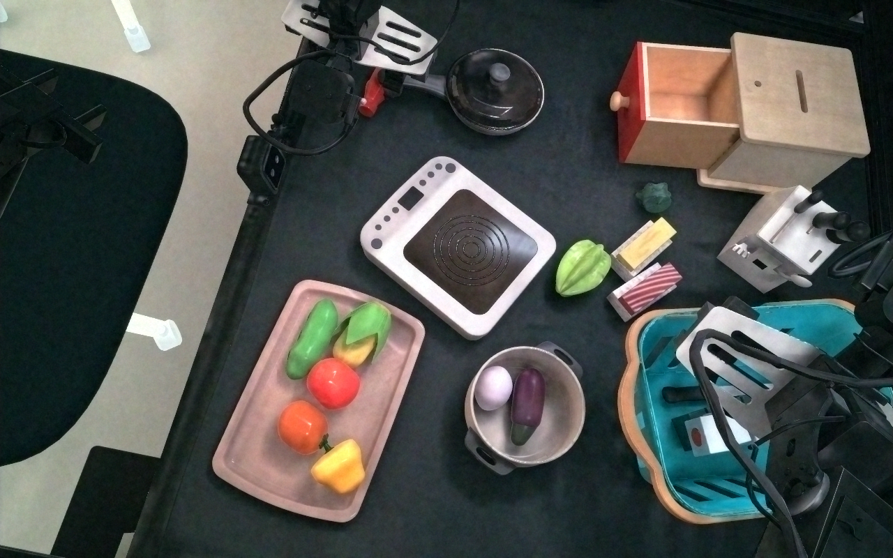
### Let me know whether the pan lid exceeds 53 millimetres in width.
yes

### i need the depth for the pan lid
About 740 millimetres from the camera.

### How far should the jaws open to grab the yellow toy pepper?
I'd say 43 millimetres.

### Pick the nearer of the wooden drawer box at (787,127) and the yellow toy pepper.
Pretty sure it's the yellow toy pepper.

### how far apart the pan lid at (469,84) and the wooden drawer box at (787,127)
approx 358 millimetres

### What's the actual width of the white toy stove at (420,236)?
Approximately 178 millimetres.

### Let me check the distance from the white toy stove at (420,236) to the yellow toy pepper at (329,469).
Just about 257 millimetres.

